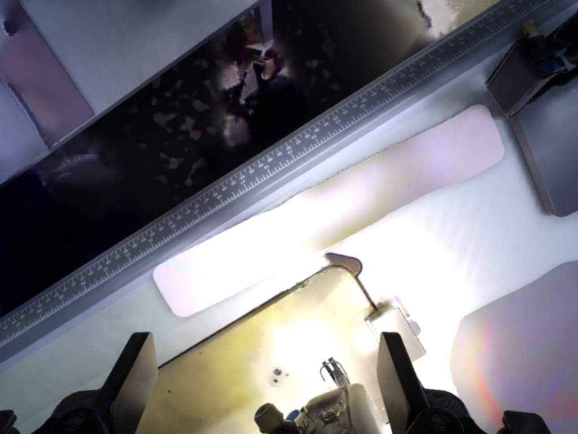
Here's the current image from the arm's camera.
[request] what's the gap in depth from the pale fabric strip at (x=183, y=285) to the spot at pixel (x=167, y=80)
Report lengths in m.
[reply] approx. 0.679 m
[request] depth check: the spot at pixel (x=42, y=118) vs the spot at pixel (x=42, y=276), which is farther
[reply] the spot at pixel (x=42, y=276)
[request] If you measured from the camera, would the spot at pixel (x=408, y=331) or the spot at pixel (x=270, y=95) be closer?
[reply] the spot at pixel (x=408, y=331)
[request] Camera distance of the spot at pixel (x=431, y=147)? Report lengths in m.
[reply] approx. 0.366 m
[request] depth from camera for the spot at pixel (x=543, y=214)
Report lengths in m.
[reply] approx. 0.382 m
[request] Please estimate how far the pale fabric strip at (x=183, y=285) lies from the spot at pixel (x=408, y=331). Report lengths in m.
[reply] approx. 0.214 m
